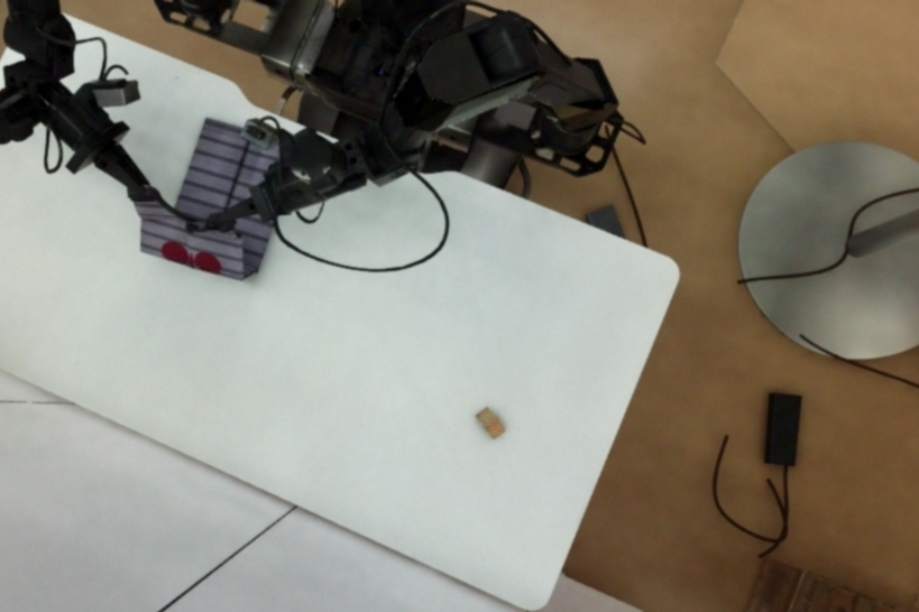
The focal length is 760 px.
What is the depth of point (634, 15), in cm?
203.3
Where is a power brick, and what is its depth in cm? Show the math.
Position in the image: (788, 408)
Endpoints: (778, 464), (785, 393)
Size in the image = √((785 − 778)² + (464 − 393)²) = 71 px
True size ≈ 17.6 cm
Depth = focal length × true size ÷ size in the image = 760 × 17.6 ÷ 71 = 188.4 cm
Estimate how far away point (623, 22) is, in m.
2.032
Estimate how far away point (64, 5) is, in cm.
212.5
